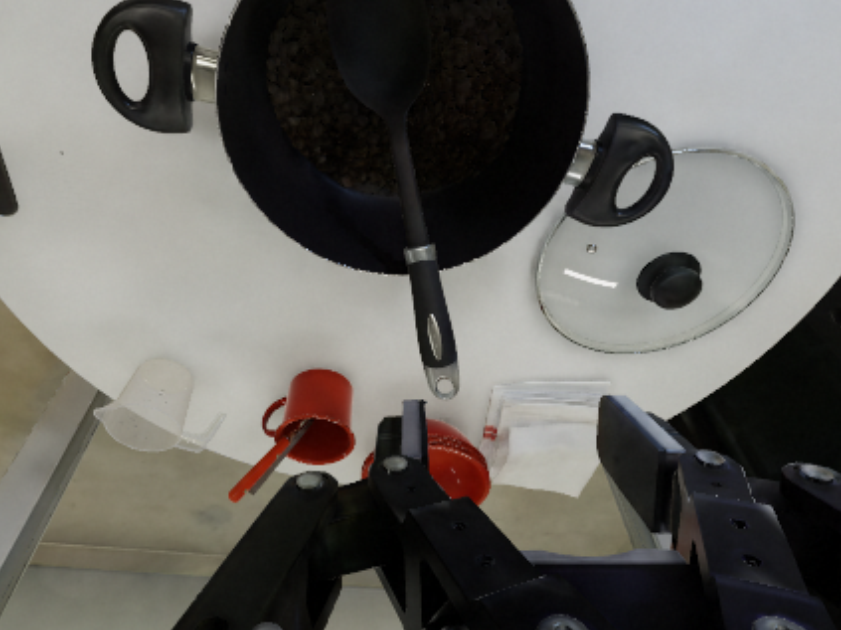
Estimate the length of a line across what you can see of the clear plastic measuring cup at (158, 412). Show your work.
Physical size ≈ 11.3 cm
Edges: (129, 381), (197, 453)
Size in the image = sqrt((197 - 129)^2 + (453 - 381)^2) = 99 px
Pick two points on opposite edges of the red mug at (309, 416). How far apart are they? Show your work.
Physical size ≈ 11.2 cm
Edges: (309, 370), (309, 465)
Size in the image = 465 - 370 = 95 px
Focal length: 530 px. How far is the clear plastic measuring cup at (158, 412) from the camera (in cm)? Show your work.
Distance = focal length * physical size / size in the image = 530 * 11.3 / 99 = 60.5 cm
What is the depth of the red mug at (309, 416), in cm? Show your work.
Distance = focal length * physical size / size in the image = 530 * 11.2 / 95 = 62.5 cm
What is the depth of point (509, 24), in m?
0.40
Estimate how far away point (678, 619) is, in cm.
7.8
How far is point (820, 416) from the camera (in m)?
0.75
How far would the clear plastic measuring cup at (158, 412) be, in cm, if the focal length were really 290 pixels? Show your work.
Distance = focal length * physical size / size in the image = 290 * 11.3 / 99 = 33.1 cm
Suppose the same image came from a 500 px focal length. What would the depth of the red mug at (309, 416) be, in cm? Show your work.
Distance = focal length * physical size / size in the image = 500 * 11.2 / 95 = 58.9 cm
